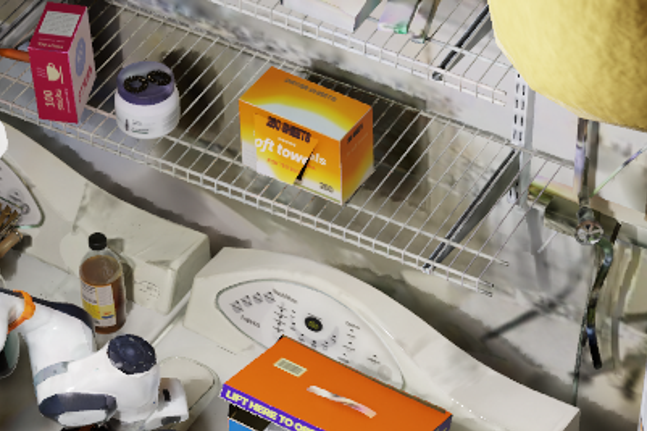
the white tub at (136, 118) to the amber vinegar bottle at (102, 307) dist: 0.32 m
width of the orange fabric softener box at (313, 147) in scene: 0.22 m
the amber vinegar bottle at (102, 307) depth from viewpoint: 3.91 m
